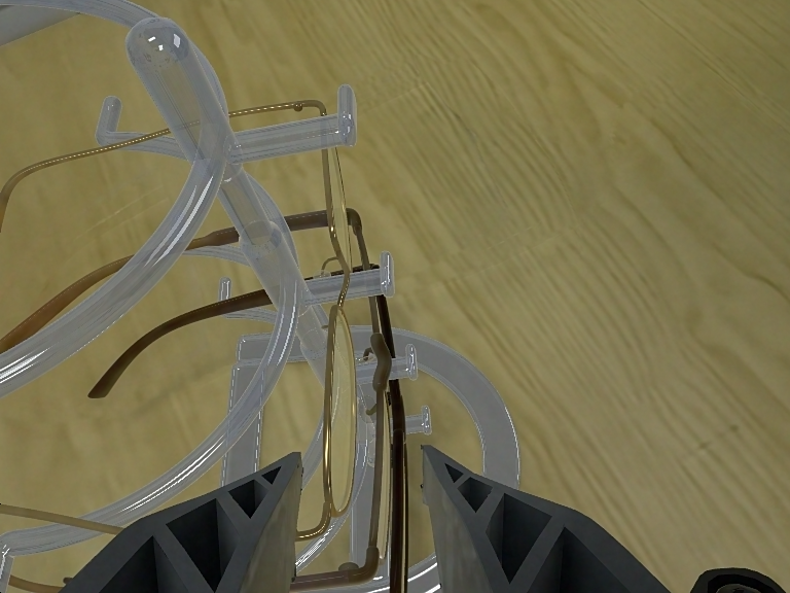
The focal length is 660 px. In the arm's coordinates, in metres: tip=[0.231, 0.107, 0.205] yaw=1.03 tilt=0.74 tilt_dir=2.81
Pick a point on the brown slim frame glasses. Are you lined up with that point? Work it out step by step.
Brown slim frame glasses: at (355, 573)
Going straight down, the gripper lands at: (443, 590)
Gap right in the picture ~ -0.016 m
Gap up in the picture ~ -0.005 m (measured in the arm's xy plane; from this camera angle, the point appears above the landing spot)
Picture right, in the arm's axes = (cos(yaw), sin(yaw)) = (cos(1.03), sin(1.03)) = (0.515, 0.857)
Picture up, in the arm's axes = (-sin(yaw), cos(yaw)) = (-0.857, 0.515)
Move = gap right * picture right + gap up * picture up = -0.016 * (0.515, 0.857) + (-0.005) * (-0.857, 0.515) = (-0.004, -0.016) m
Target = tip + move = (0.231, 0.107) + (-0.004, -0.016) = (0.227, 0.091) m
Distance to move = sqrt((-0.004)**2 + (-0.016)**2) = 0.016 m
Lined up (within 0.02 m)? 0.016 < 0.02, so yes
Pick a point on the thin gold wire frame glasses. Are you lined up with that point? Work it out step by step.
Thin gold wire frame glasses: at (340, 370)
Going straight down, the gripper lands at: (443, 590)
Gap right in the picture ~ -0.010 m
Gap up in the picture ~ 0.037 m
Picture right, in the arm's axes = (cos(yaw), sin(yaw)) = (cos(1.03), sin(1.03)) = (0.515, 0.857)
Picture up, in the arm's axes = (-sin(yaw), cos(yaw)) = (-0.857, 0.515)
Move = gap right * picture right + gap up * picture up = -0.010 * (0.515, 0.857) + 0.037 * (-0.857, 0.515) = (-0.037, 0.010) m
Target = tip + move = (0.231, 0.107) + (-0.037, 0.010) = (0.194, 0.117) m
Distance to move = sqrt((-0.037)**2 + 0.010**2) = 0.038 m
Lined up (within 0.02 m)? 0.038 >= 0.02, so no
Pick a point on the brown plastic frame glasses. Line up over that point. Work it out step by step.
Brown plastic frame glasses: at (399, 422)
Going straight down, the gripper lands at: (443, 590)
Gap right in the picture ~ -0.009 m
Gap up in the picture ~ 0.058 m
Picture right, in the arm's axes = (cos(yaw), sin(yaw)) = (cos(1.03), sin(1.03)) = (0.515, 0.857)
Picture up, in the arm's axes = (-sin(yaw), cos(yaw)) = (-0.857, 0.515)
Move = gap right * picture right + gap up * picture up = -0.009 * (0.515, 0.857) + 0.058 * (-0.857, 0.515) = (-0.054, 0.022) m
Target = tip + move = (0.231, 0.107) + (-0.054, 0.022) = (0.177, 0.129) m
Distance to move = sqrt((-0.054)**2 + 0.022**2) = 0.058 m
Lined up before moving (within 0.02 m)? 0.058 >= 0.02, so no
